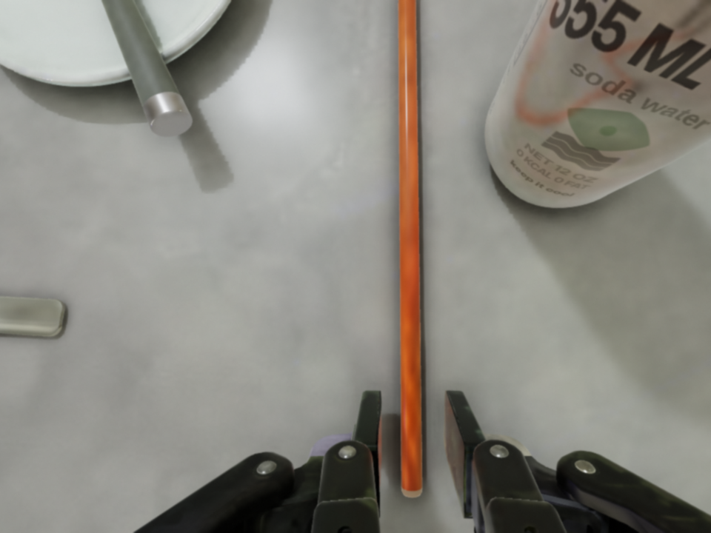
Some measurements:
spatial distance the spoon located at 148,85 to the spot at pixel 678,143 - 17.7 cm
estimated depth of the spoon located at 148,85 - 14.9 cm
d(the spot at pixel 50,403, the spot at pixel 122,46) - 15.0 cm
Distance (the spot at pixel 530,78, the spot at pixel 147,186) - 16.2 cm
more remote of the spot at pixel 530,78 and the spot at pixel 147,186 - The spot at pixel 147,186
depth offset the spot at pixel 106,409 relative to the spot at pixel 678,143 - 7.9 cm
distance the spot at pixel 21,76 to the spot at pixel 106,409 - 16.0 cm
